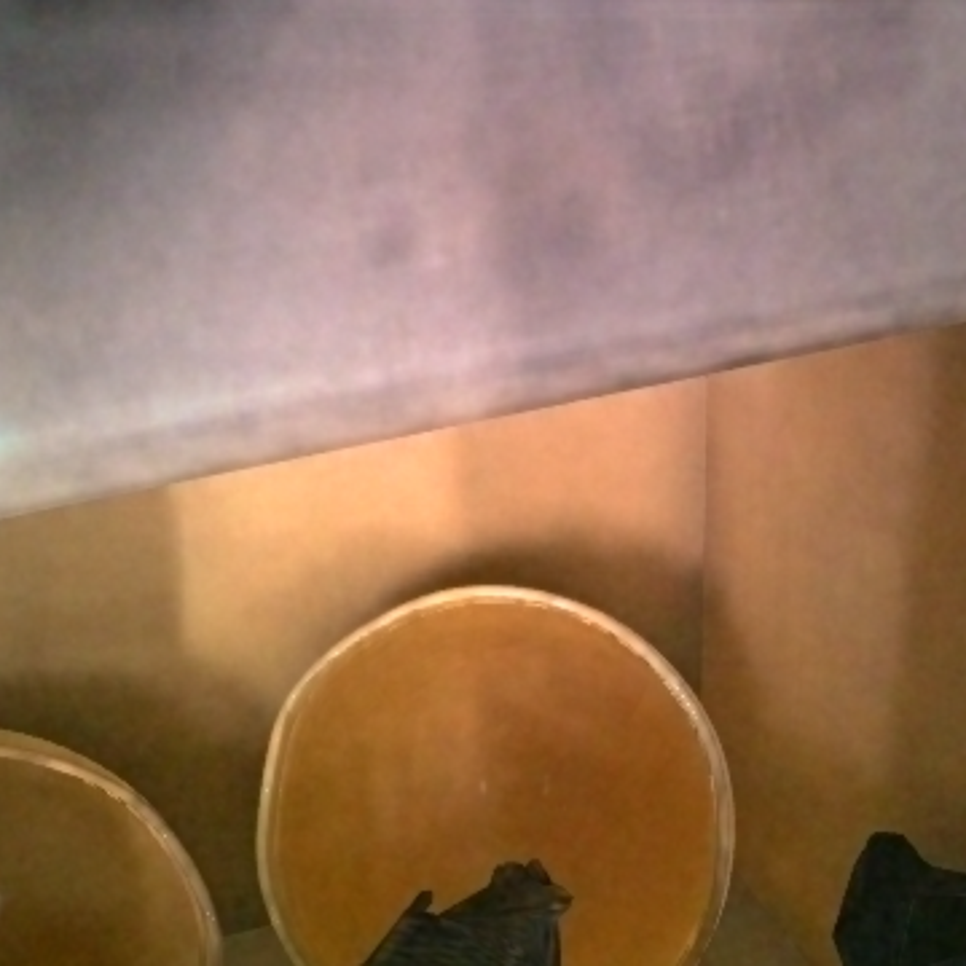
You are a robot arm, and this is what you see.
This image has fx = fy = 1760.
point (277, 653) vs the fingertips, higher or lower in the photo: higher
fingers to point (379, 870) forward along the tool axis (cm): 2.0
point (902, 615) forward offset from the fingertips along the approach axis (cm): 0.8
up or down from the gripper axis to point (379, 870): down
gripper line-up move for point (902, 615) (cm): right 1.6, up 2.2
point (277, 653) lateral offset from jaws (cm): left 3.8
